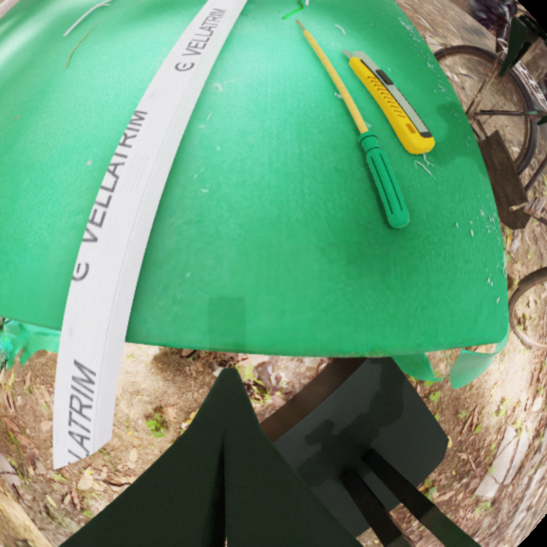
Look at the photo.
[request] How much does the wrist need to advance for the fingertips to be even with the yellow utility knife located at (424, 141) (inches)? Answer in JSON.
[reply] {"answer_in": 6.4}
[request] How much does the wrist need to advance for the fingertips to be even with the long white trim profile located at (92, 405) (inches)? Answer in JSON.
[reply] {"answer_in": 1.2}
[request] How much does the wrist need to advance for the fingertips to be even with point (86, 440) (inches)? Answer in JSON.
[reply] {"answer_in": 0.6}
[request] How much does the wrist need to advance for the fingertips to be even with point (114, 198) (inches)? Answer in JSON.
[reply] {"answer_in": 4.3}
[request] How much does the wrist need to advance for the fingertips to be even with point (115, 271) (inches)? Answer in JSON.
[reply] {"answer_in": 3.2}
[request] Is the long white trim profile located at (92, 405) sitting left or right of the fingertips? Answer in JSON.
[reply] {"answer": "left"}
